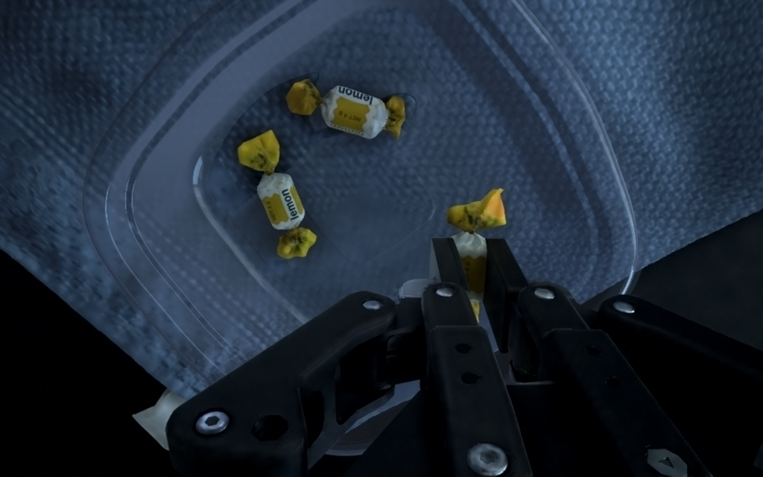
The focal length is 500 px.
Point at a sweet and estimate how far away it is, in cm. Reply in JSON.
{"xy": [358, 112], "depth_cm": 19.6}
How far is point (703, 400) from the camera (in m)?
0.105
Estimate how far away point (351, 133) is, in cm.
20.5
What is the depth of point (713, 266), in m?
0.248
